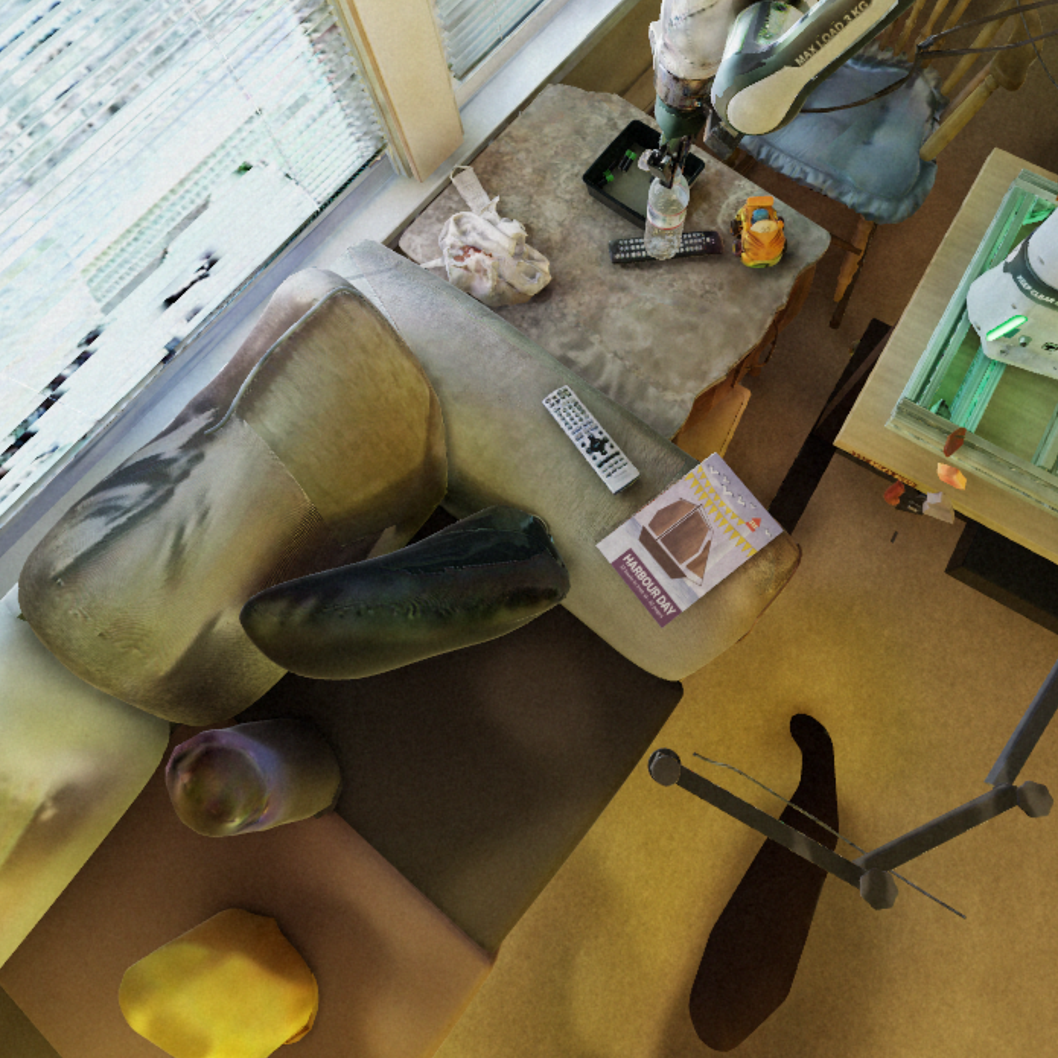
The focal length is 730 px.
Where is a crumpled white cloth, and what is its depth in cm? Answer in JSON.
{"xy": [468, 244], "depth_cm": 129.7}
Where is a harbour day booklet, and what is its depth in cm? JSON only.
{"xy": [707, 525], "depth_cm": 107.9}
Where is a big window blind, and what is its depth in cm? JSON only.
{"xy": [181, 233], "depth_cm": 115.5}
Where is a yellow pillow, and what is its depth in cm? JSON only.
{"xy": [191, 996], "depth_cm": 95.0}
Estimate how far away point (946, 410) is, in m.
1.07
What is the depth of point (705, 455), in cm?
159.3
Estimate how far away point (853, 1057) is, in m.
1.50
